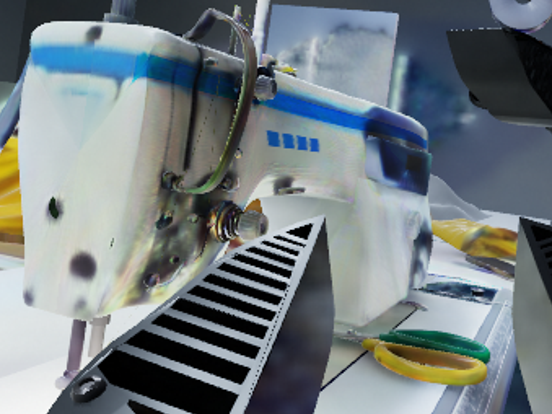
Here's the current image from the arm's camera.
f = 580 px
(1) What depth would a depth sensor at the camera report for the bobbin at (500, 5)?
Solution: 15.8 cm.
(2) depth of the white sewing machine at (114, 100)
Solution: 31.9 cm.
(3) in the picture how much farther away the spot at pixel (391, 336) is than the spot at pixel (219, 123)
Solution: 17.2 cm.
